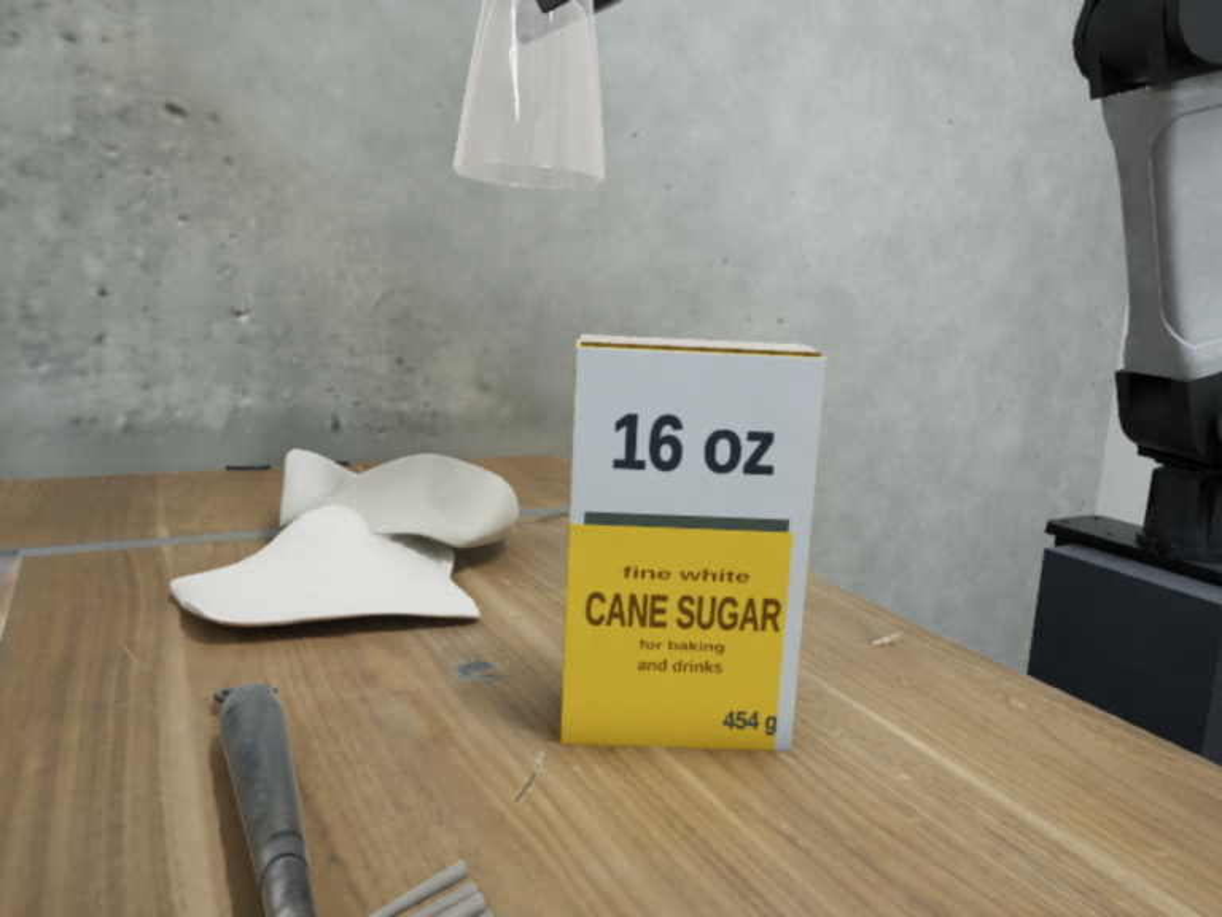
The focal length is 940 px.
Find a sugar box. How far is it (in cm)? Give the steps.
Location: (731, 503)
Opposite edges: (682, 747), (701, 340)
Apparent size = sqrt((701 - 682)**2 + (747 - 340)**2) = 407 px
True size ~ 16.8 cm
Depth = focal length * true size / apparent size = 940 * 16.8 / 407 = 38.8 cm
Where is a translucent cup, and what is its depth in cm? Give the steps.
Location: (516, 137)
Opposite edges: (466, 94), (599, 94)
Apparent size = 599 - 466 = 133 px
True size ~ 7.1 cm
Depth = focal length * true size / apparent size = 940 * 7.1 / 133 = 50.2 cm
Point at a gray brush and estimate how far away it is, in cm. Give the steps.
Location: (263, 779)
Opposite edges: (238, 808), (299, 797)
Apparent size = sqrt((299 - 238)**2 + (808 - 797)**2) = 62 px
True size ~ 1.9 cm
Depth = focal length * true size / apparent size = 940 * 1.9 / 62 = 28.8 cm
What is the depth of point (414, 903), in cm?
24.1
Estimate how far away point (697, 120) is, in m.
1.013
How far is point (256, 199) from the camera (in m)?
0.838
